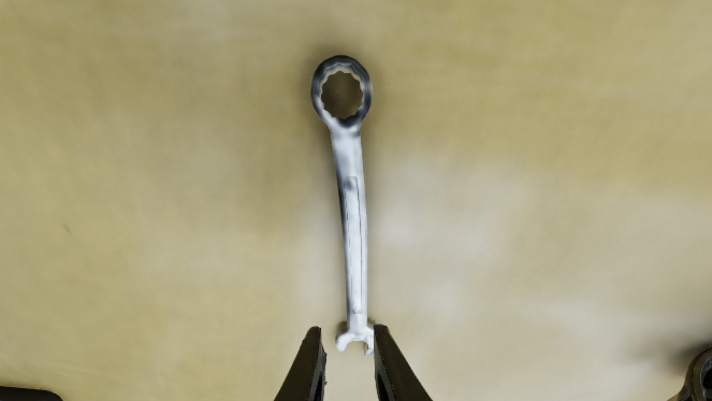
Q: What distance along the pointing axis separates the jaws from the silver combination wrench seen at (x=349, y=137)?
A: Something like 1.3 in.
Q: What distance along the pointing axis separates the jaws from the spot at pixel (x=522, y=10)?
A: Something like 1.7 in.
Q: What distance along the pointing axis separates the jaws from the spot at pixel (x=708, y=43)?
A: Something like 1.6 in.
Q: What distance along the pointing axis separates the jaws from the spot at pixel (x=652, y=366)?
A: Something like 1.7 in.
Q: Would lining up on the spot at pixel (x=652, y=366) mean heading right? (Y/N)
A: Y
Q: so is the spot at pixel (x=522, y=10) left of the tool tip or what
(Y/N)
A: N
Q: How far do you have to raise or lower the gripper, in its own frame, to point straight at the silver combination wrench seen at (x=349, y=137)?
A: The gripper should go 2.8 in up.
